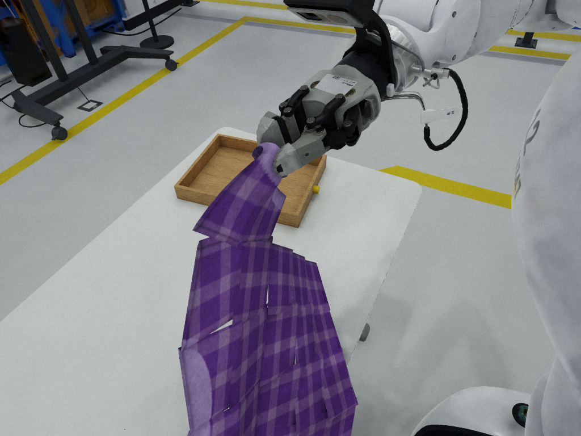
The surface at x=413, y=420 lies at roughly 3.9 ft from the camera.
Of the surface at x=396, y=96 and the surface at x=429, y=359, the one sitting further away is the surface at x=429, y=359.
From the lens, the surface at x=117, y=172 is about 7.0 ft away.
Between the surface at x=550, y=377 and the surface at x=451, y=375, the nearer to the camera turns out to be the surface at x=550, y=377.
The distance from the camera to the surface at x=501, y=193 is 6.0 ft.
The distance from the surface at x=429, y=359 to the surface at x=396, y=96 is 3.7 ft.
